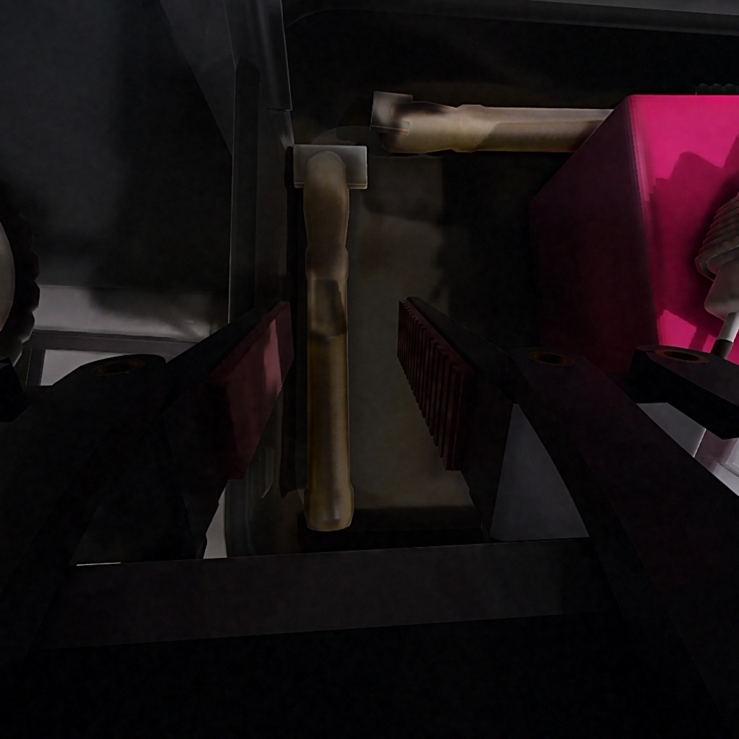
measured distance the beige-brown stick near column 328, row 299 to the long beige stick near column 501, row 134: 12.7 cm.
camera depth of the long beige stick near column 501, row 134: 17.7 cm.
the surface at column 576, row 182 z distance from camera: 16.0 cm.
the surface at column 431, row 109 depth: 17.4 cm.
